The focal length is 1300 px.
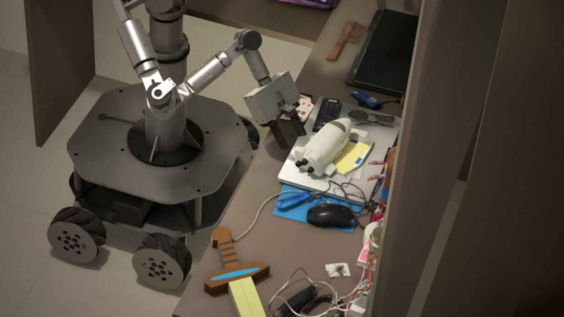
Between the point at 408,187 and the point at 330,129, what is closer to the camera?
the point at 408,187

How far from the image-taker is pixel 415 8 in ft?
13.30

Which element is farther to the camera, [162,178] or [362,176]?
[162,178]

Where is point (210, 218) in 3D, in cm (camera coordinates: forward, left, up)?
(421.8, 23.0, -19.4)

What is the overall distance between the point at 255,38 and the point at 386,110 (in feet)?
1.80

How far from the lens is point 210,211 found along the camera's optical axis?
4.24 meters

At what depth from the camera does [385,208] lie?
3362mm

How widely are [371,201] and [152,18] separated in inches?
37.44

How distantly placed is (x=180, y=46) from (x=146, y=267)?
2.364ft

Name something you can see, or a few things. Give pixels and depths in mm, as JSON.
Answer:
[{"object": "black wired mouse", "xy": [326, 218], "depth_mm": 3303}, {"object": "wooden comb", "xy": [344, 33], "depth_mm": 3921}, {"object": "toy sword", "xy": [240, 284], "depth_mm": 3126}, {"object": "sunglasses", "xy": [357, 116], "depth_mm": 3593}]

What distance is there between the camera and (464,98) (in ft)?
11.69

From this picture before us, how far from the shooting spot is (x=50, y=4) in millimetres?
4383

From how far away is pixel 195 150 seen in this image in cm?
420.3

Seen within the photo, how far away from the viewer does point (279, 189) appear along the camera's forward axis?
3.42 meters

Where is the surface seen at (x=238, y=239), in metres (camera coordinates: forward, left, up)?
(3.272, 0.109, -0.203)

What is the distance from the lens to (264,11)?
3991 mm

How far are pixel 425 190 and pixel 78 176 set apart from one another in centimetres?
144.6

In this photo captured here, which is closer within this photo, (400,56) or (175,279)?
(400,56)
